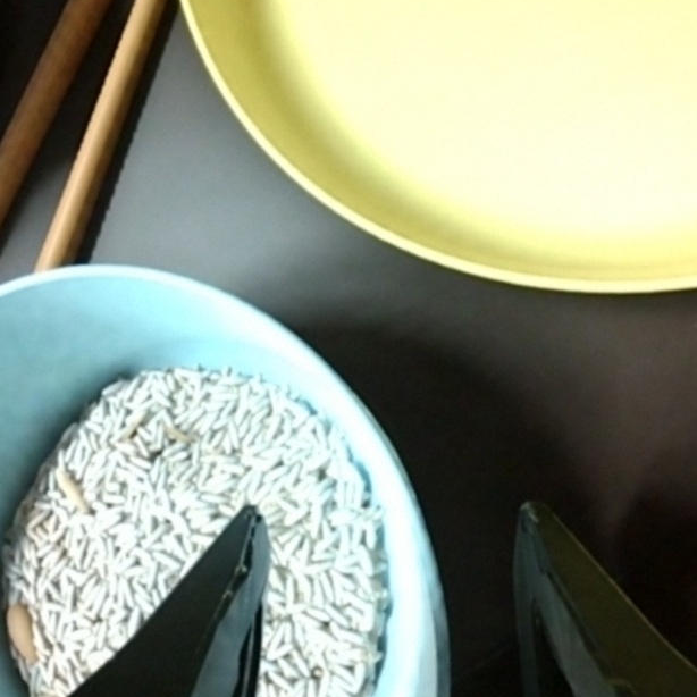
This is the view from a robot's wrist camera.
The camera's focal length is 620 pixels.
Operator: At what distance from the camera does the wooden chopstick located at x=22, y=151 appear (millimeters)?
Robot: About 162 mm.
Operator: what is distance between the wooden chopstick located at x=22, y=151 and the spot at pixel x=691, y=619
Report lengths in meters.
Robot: About 0.184 m.
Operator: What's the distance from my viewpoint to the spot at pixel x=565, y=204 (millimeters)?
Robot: About 129 mm.
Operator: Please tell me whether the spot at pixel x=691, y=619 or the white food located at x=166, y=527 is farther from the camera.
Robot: The white food located at x=166, y=527.
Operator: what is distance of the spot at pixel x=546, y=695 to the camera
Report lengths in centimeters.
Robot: About 8.2 cm.
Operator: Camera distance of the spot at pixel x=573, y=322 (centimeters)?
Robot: About 13.2 cm.
